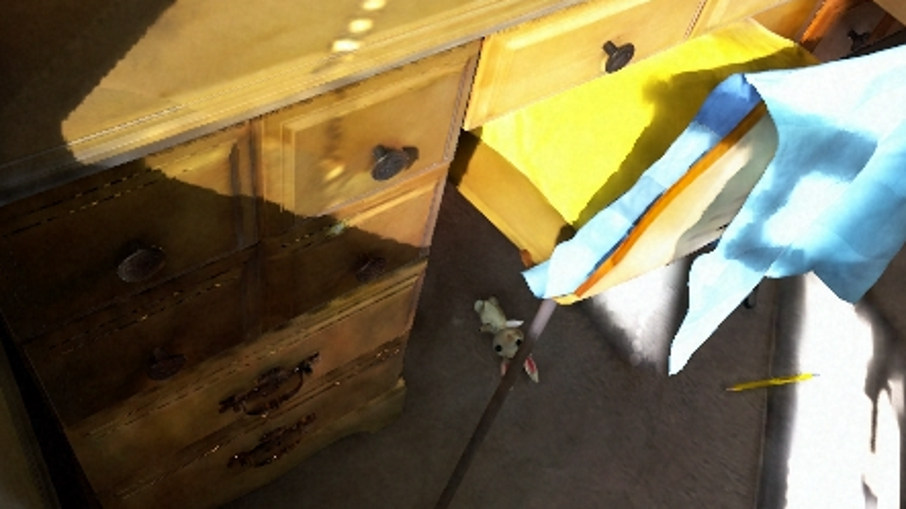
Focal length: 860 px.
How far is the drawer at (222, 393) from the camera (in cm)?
79.6
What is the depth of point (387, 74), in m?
0.60
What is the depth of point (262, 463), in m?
0.96
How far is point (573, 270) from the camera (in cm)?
82.4
